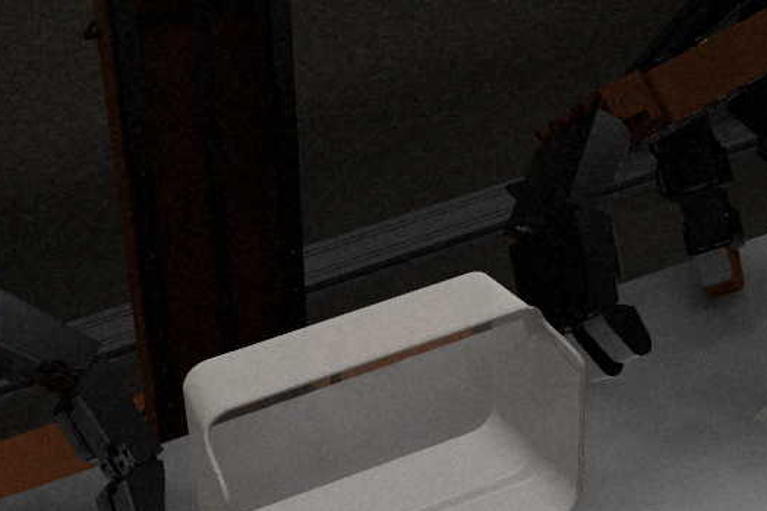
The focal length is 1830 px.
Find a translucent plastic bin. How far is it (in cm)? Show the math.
Location: (489, 454)
Edge pixels: (199, 505), (585, 377)
Size in pixels = √((585 - 199)² + (505 - 377)²) = 407 px
Physical size ≈ 24.3 cm
Distance = focal length × physical size / size in pixels = 1830 × 24.3 / 407 = 109.3 cm
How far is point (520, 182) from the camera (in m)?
2.467
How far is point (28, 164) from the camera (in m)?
2.588
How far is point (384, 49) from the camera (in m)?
2.787
